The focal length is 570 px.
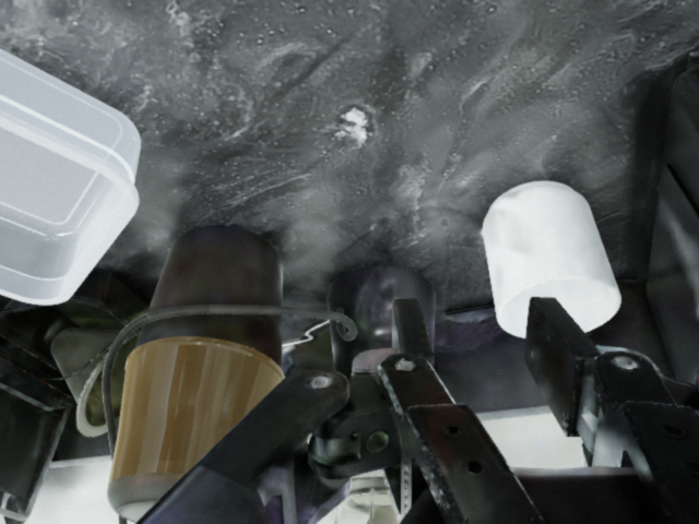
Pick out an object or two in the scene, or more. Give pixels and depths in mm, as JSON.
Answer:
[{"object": "cord", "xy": [113, 353], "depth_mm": 405}, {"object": "white mug", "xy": [575, 270], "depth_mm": 360}]

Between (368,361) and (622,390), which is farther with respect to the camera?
(368,361)

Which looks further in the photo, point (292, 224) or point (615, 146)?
point (292, 224)

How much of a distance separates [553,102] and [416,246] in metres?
0.160

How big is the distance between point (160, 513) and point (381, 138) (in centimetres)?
32.6

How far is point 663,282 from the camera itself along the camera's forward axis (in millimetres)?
428

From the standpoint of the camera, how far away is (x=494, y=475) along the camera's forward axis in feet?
0.279

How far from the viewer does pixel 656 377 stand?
0.118 meters

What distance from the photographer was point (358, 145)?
0.389 m

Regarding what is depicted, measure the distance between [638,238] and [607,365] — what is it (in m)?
0.390

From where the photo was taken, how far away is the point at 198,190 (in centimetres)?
42.3

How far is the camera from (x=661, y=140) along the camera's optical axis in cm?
38.6

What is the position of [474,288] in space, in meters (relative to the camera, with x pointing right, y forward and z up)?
(0.113, 0.526, -0.024)

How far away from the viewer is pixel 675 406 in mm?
102

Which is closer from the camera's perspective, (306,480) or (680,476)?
(680,476)

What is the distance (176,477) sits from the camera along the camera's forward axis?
0.330 meters

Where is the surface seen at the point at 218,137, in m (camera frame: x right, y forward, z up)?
(-0.088, 0.382, 0.084)

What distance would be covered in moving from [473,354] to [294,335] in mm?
184
